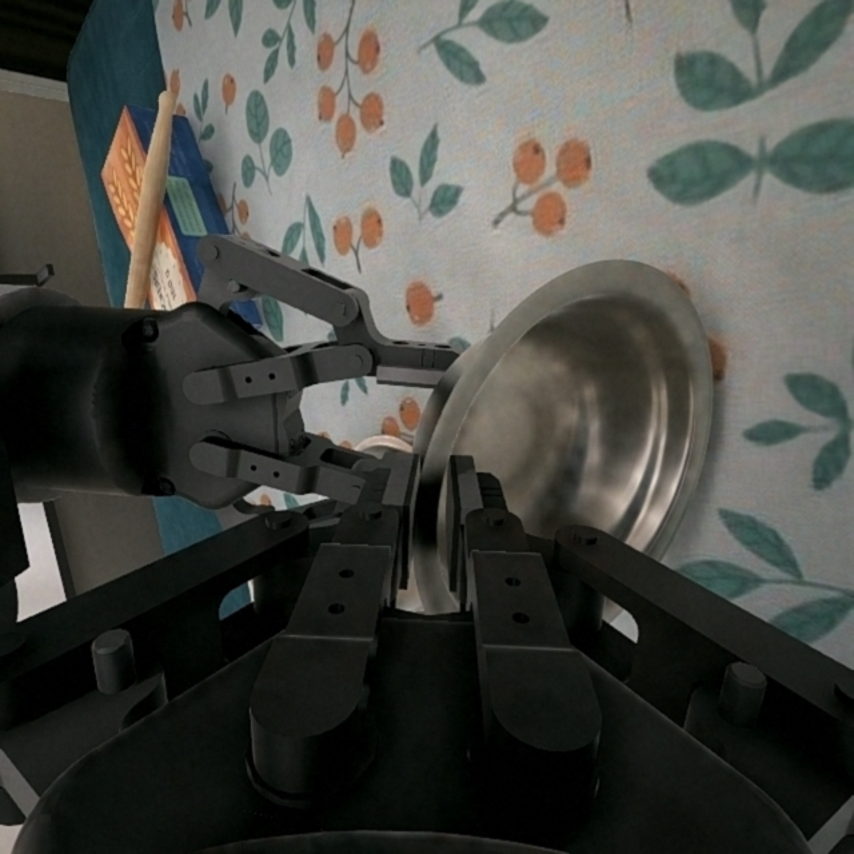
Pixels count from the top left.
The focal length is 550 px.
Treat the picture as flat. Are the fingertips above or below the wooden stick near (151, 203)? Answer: Below.
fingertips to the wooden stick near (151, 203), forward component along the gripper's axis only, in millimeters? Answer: About 306 mm.
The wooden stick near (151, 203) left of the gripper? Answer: Yes.
